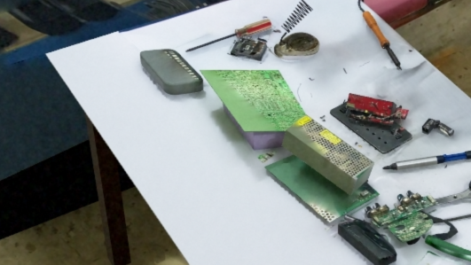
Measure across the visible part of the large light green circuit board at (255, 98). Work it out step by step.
True size ≈ 14.8 cm
Endpoints: (229, 116), (285, 80)
Apparent size = √((285 - 229)² + (116 - 80)²) = 67 px
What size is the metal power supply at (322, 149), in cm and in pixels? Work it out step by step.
True size ≈ 18.2 cm
Endpoints: (290, 126), (365, 181)
Apparent size = √((365 - 290)² + (181 - 126)²) = 93 px
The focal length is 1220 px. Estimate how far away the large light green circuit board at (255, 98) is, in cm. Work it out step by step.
Distance from the camera = focal length · true size / apparent size = 1220 · 14.8 / 67 = 269.5 cm
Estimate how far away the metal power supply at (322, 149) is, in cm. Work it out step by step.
Distance from the camera = focal length · true size / apparent size = 1220 · 18.2 / 93 = 238.8 cm
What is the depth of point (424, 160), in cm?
243.9
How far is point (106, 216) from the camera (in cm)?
294.0
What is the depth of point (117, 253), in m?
3.031
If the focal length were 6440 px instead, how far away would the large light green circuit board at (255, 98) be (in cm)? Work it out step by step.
Distance from the camera = focal length · true size / apparent size = 6440 · 14.8 / 67 = 1422.6 cm
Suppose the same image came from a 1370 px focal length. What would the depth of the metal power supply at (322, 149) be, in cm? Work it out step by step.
Distance from the camera = focal length · true size / apparent size = 1370 · 18.2 / 93 = 268.1 cm
